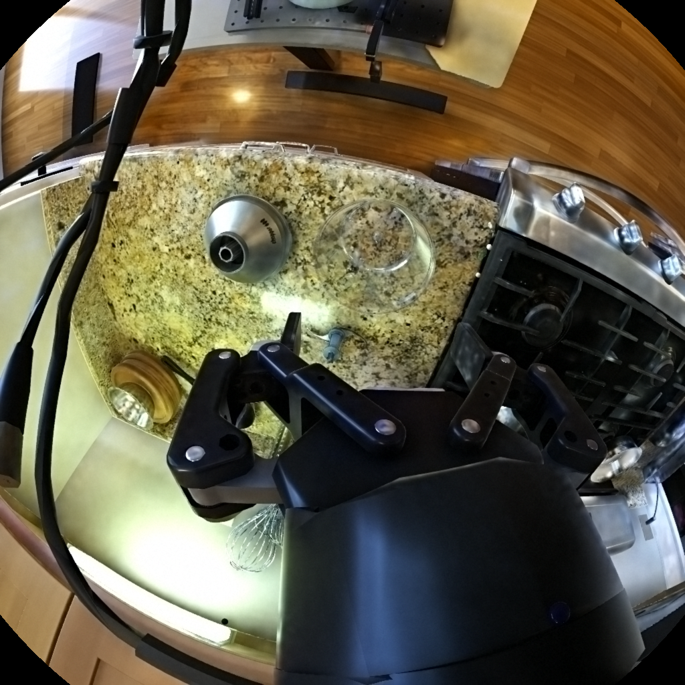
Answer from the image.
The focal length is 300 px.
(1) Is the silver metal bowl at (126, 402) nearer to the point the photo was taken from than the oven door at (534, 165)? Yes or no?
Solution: No
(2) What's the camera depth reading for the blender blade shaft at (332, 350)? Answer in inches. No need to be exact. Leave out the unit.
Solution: 18
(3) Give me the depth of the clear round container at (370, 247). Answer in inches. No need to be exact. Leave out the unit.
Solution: 16
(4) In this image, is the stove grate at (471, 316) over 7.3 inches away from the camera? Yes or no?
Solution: Yes
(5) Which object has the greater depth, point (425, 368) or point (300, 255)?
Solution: point (425, 368)
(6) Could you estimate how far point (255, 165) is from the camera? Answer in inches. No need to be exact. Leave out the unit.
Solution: 14
